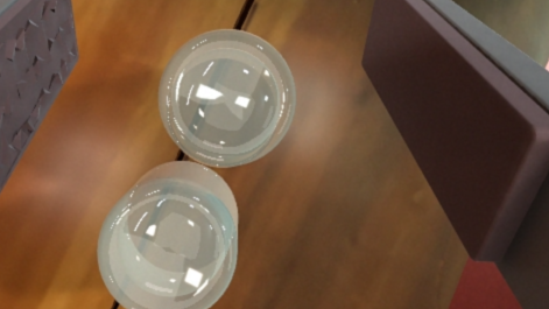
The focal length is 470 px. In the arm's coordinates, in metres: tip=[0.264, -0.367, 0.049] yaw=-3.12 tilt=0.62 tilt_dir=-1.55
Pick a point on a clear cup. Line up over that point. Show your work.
Clear cup: pixel (234, 124)
Going straight down, the gripper lands at: (220, 58)
Offset right in the image ≈ 0.005 m
Offset up in the image ≈ -0.020 m
Image right, in the arm's axes = (cos(yaw), sin(yaw)) = (cos(-3.12), sin(-3.12)) = (-1.000, -0.022)
Image up, in the arm's axes = (-sin(yaw), cos(yaw)) = (0.022, -1.000)
Move = offset right × image right + offset up × image up = 0.005 × (-1.000, -0.022) + (-0.020) × (0.022, -1.000) = (-0.005, 0.020) m
New position = tip + move = (0.264, -0.367) + (-0.005, 0.020) = (0.259, -0.347) m
Distance to move = √((-0.005)² + 0.020²) = 0.021 m
Already lined up (within 0.02 m)? 0.021 ≥ 0.02, so no
